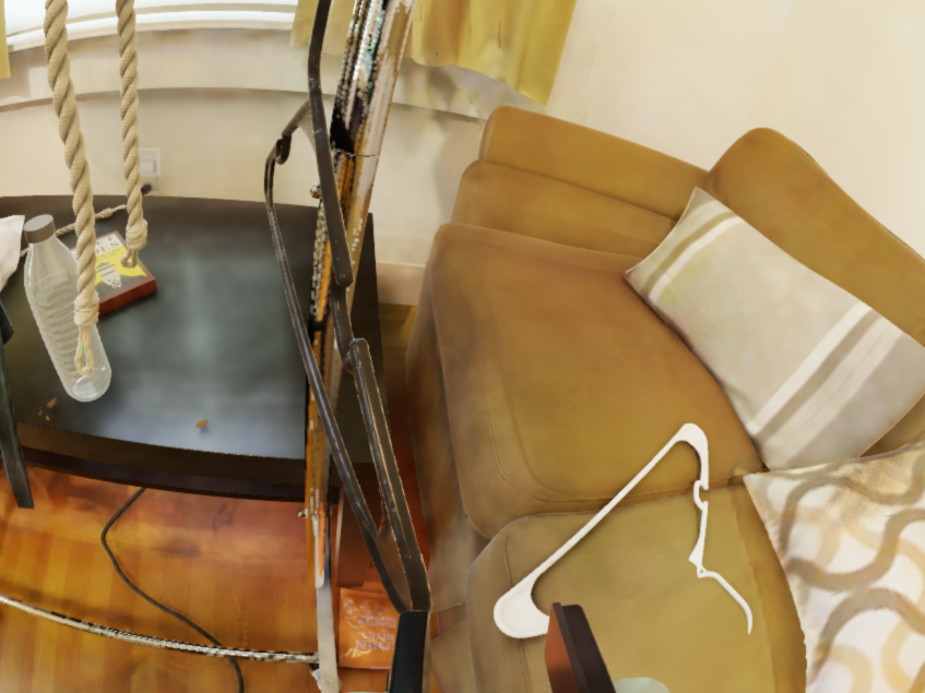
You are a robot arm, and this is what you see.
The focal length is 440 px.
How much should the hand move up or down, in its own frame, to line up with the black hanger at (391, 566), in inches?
Down 0.6 in
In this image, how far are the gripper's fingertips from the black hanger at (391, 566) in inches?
2.5 in
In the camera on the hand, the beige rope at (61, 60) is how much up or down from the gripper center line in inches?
Up 7.5 in
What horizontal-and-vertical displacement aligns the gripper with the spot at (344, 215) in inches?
Left 2.5 in, up 4.9 in
